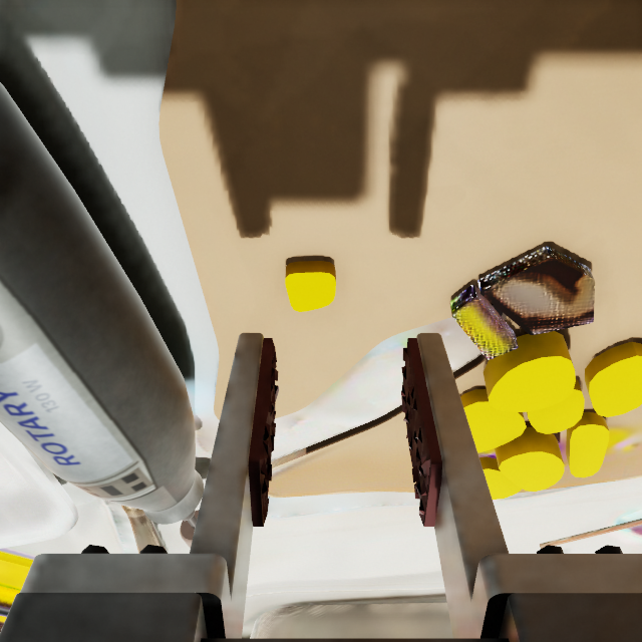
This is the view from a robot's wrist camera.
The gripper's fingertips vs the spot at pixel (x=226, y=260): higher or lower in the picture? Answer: lower
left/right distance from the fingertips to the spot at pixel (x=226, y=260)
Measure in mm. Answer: left by 29
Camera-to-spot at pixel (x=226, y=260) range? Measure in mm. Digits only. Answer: 185
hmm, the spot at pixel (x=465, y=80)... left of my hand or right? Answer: right
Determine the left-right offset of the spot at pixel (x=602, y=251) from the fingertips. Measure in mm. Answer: right by 69
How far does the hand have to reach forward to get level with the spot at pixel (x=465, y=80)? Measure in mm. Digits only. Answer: 24
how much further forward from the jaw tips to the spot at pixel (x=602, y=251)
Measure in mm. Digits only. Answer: 35
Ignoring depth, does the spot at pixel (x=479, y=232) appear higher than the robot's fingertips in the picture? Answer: yes
